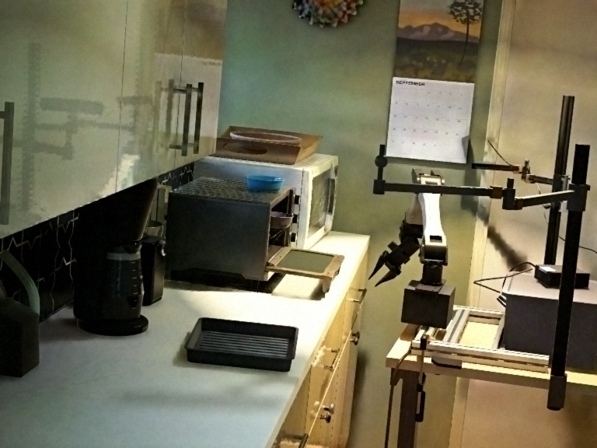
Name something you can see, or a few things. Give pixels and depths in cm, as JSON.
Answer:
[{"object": "blue bowl", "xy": [274, 183], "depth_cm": 320.2}, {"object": "toaster oven", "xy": [214, 227], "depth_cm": 305.5}, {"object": "black kitchen appliance", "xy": [93, 233], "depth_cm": 247.1}, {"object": "black baking tray", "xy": [237, 342], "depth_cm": 252.8}, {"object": "wall calendar", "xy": [421, 61], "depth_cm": 399.5}]

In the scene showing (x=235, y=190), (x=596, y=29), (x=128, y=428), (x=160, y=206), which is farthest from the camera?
(x=596, y=29)

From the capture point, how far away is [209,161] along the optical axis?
3.555m

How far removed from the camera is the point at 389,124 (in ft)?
13.283

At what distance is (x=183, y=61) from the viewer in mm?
2143

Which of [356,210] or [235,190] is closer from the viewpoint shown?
[235,190]

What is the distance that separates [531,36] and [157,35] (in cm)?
231.7

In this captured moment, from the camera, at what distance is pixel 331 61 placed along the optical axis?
13.316 feet

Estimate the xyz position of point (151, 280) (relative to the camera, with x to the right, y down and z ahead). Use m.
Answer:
(-0.381, 0.146, 2.780)

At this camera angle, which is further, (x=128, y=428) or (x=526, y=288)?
(x=526, y=288)

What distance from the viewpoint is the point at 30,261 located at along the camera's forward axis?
2447mm

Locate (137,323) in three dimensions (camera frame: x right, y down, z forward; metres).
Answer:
(-0.380, 0.235, 2.532)

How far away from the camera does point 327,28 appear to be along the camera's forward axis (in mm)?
4041

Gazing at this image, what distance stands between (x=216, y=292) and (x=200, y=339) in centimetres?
48.1

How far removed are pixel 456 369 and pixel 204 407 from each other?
3.776 ft

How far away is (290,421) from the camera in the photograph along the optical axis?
7.453 feet

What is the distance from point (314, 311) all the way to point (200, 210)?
0.449m

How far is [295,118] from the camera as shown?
4.115 meters
